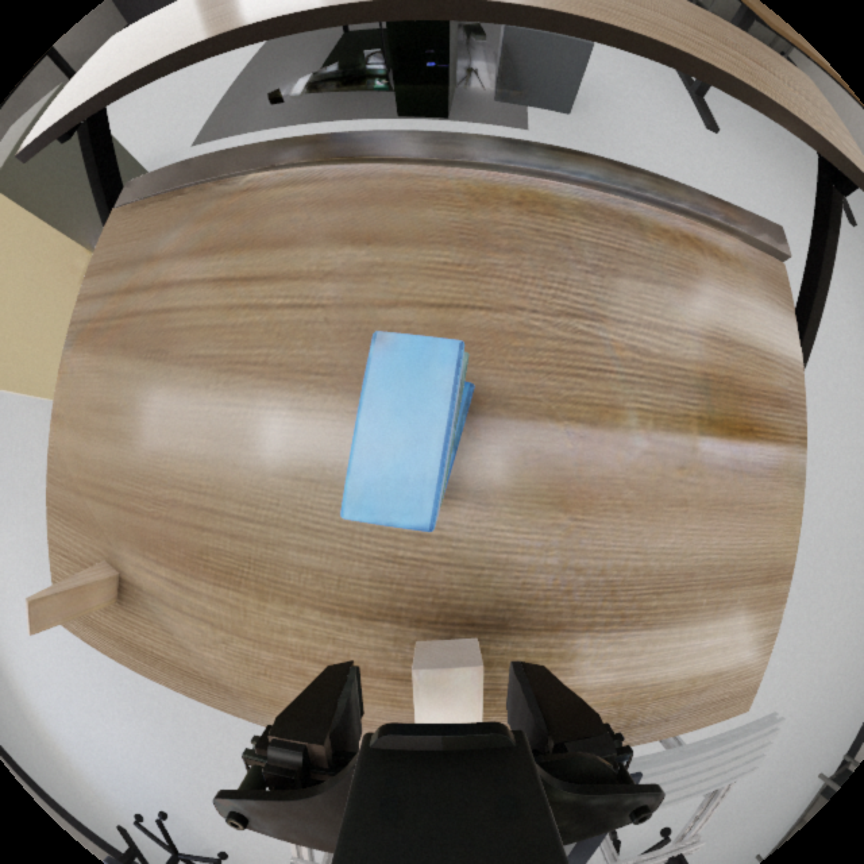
How big is the sideways gap from the hand to the surface at (513, 228), and which way in centimeters?
Answer: 5.1 centimeters to the right
How big is the sideways gap from the hand to the surface at (274, 239), and which way in centimeters?
Answer: 10.6 centimeters to the left
How big is the sideways gap from the hand to the surface at (424, 328), and which way in centimeters?
Answer: 0.5 centimeters to the left
